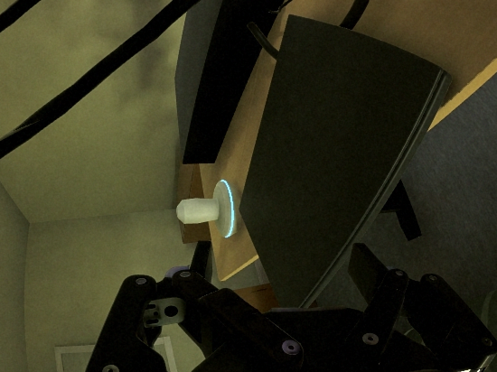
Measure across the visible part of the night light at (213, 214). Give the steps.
True size ≈ 9.1 cm
Endpoints: (205, 198), (224, 236)
Size in pixels = sqrt((224 - 205)^2 + (236 - 198)^2) = 42 px
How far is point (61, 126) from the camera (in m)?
1.444
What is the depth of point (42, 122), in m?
0.039
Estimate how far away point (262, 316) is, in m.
0.077
